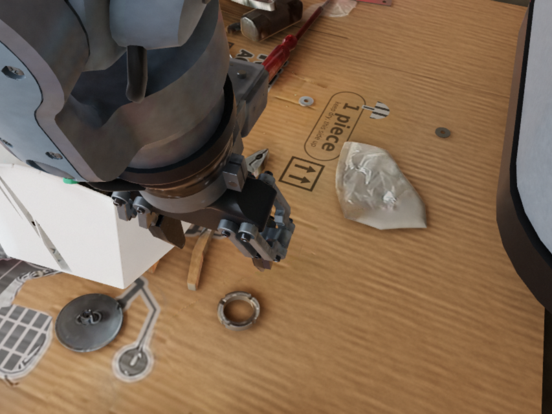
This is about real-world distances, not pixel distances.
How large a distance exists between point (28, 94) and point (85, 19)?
2.3 cm

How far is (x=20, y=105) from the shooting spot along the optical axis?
0.491 ft

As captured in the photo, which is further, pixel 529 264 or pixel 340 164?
pixel 340 164

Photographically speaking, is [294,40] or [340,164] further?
[294,40]

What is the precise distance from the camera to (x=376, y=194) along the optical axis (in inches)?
24.80

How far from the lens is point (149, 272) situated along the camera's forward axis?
56.7cm

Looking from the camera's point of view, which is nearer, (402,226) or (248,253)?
(248,253)

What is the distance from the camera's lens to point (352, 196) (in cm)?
63.0

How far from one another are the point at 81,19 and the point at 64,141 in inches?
1.68

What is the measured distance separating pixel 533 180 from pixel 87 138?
16.11 inches

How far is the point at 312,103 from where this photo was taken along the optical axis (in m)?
0.74

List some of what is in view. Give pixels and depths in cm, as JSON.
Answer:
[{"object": "grey combination pliers", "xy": [206, 242], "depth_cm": 58.2}, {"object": "notched metal ring", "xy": [228, 299], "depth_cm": 54.2}, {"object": "red handled screwdriver", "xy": [274, 65], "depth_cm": 76.4}, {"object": "clear bag", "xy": [380, 196], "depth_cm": 62.7}, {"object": "black round disc", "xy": [77, 332], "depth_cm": 51.5}]

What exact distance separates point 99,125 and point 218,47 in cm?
5.2

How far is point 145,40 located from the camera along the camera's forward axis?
0.519 ft

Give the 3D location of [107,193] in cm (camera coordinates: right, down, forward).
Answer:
(-16.7, -1.4, 57.8)

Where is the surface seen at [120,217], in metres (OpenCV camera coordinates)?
(-0.096, 0.007, 0.362)

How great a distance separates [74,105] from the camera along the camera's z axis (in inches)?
6.63

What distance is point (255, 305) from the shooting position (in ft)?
1.77
